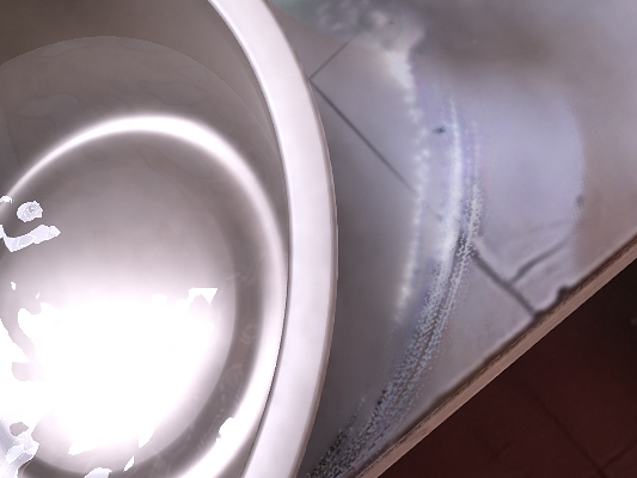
(1) What depth does the camera see the point at (421, 451) at?
Solution: 1.008 meters
(2) What's the front-to-back distance from the point at (144, 11) to the point at (589, 463), relative to the camera?
Solution: 0.645 meters
(3) Can you tell me whether the point at (588, 458) or the point at (277, 402) is closer to the camera?
Solution: the point at (277, 402)
(4) Depth of the point at (288, 200) from the viewer?
Solution: 0.195 meters
(5) Is it more than 0.49 meters from the camera to the point at (310, 115)? (yes/no)
Solution: no
